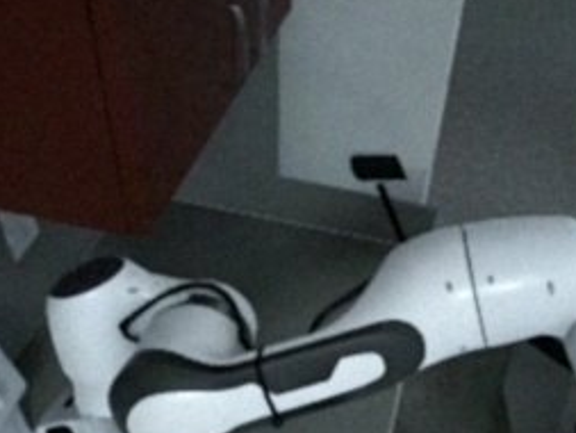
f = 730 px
Prompt: Which of the two, the surface at x=290, y=96 or the surface at x=506, y=420, is further from the camera?
Response: surface at x=506, y=420

Prompt: Tell me whether the surface at x=549, y=386 is closer to the camera than the surface at x=94, y=169. (yes/no)
Response: no

Prompt: Which one is more in the foreground, the surface at x=96, y=67 or the surface at x=417, y=183?
Response: surface at x=96, y=67

Prompt: Estimate depth: the surface at x=130, y=167. In meters, please. Leave out the unit.
Response: 0.73

